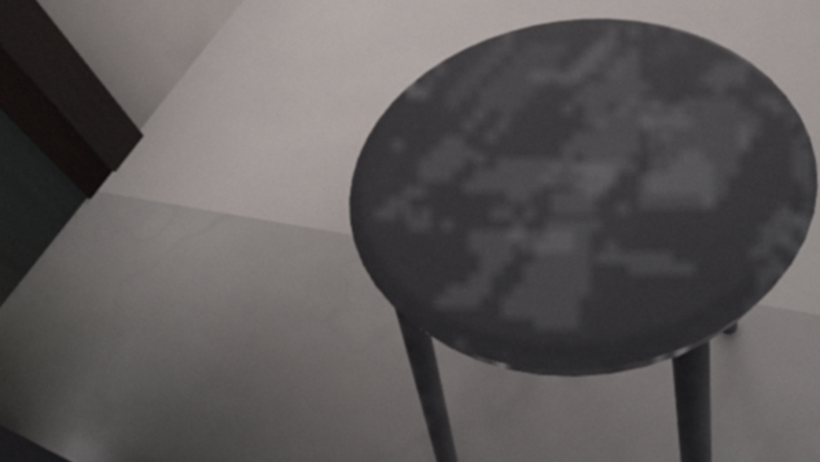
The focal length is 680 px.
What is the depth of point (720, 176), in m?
0.44
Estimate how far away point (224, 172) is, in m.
1.26
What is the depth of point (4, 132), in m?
1.13
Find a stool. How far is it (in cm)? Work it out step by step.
Location: (668, 182)
Edges: (348, 202), (743, 316)
Size in pixels = sqrt((743 - 348)^2 + (316 - 202)^2) = 411 px
True size: about 27.5 cm
Distance = focal length * true size / size in pixels = 680 * 27.5 / 411 = 45.5 cm
